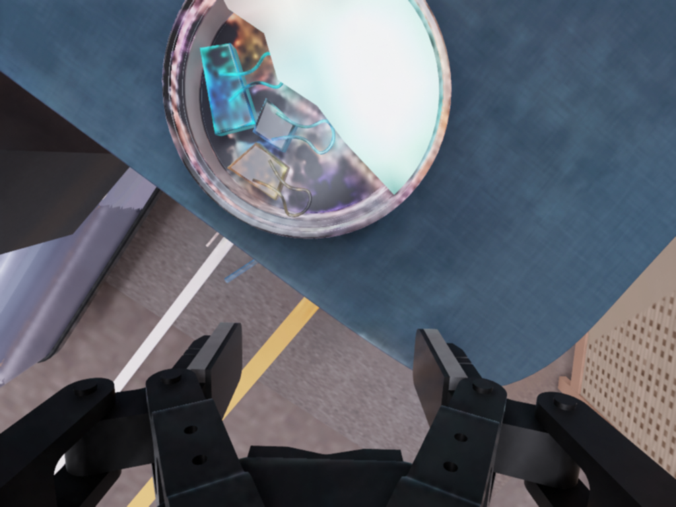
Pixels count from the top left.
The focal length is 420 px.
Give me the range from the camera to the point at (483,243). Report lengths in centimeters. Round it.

roughly 21 cm

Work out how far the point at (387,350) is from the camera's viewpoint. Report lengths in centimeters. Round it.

roughly 22 cm

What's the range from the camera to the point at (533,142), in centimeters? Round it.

roughly 20 cm

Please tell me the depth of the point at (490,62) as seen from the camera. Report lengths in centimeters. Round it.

roughly 19 cm

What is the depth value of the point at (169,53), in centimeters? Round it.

roughly 15 cm

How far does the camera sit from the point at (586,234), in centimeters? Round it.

roughly 21 cm

